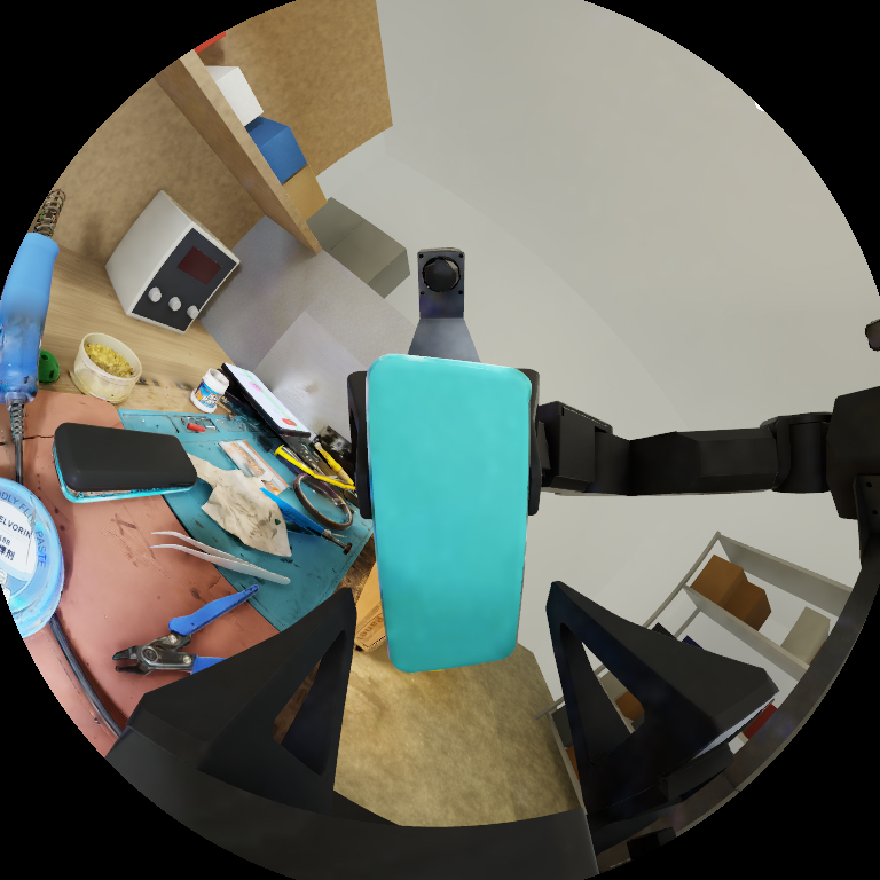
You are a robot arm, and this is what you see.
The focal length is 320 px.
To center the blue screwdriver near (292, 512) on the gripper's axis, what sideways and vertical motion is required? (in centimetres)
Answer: left 13.8 centimeters; down 6.1 centimeters
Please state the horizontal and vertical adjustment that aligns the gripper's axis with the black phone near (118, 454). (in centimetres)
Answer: left 19.7 centimeters; up 3.6 centimeters
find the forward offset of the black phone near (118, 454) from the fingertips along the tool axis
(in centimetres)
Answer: 3.8 centimeters
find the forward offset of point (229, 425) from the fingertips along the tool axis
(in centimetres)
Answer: 23.7 centimeters
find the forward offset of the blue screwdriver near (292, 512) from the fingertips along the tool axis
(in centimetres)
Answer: 15.8 centimeters
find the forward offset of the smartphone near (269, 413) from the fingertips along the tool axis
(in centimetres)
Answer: 27.4 centimeters
